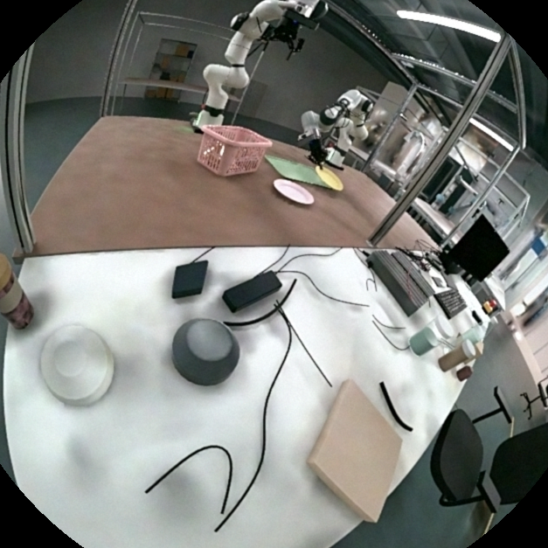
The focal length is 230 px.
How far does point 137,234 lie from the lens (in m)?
0.466

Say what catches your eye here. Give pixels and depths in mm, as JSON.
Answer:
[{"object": "yellow plate", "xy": [324, 174], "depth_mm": 1173}, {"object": "tumbler", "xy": [430, 331], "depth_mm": 538}, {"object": "power brick", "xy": [260, 284], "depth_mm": 497}, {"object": "white disc", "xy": [70, 361], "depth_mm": 227}, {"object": "flat carton", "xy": [348, 447], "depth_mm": 307}]

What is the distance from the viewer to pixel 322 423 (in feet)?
1.166

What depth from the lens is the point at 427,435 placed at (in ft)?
1.297

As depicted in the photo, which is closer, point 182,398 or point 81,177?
point 182,398

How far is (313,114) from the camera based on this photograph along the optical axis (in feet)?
3.540

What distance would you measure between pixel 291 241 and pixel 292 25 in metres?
0.746

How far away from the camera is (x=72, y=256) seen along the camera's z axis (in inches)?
14.10

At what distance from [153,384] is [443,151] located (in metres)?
1.069

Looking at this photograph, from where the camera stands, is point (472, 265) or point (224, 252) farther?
point (472, 265)

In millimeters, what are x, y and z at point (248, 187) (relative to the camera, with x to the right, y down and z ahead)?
(-96, -327, 828)

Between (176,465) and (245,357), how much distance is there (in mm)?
226

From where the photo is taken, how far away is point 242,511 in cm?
20.5

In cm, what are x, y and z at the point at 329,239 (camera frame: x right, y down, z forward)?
(19.5, -12.1, 79.5)

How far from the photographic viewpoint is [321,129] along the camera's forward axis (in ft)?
3.704

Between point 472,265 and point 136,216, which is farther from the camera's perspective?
point 472,265

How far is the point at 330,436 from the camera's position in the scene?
314mm

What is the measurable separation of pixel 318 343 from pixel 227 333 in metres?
0.225
